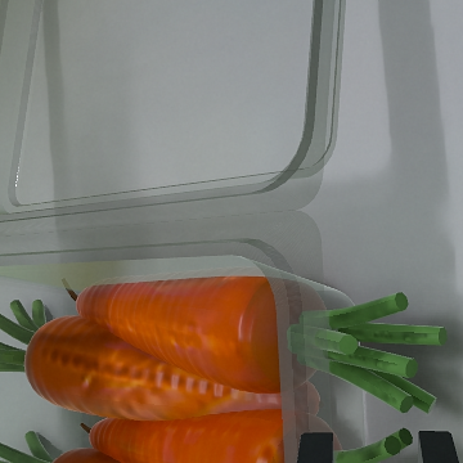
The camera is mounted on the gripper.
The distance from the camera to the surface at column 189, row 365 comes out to 0.286 metres.
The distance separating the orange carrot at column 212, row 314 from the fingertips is 0.109 metres.
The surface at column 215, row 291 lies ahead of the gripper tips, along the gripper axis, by 0.102 metres.
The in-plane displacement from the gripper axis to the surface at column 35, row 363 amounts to 0.143 metres left and 0.067 metres down.
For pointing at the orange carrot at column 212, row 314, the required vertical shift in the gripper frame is down.
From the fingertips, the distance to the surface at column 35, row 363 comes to 0.213 metres.
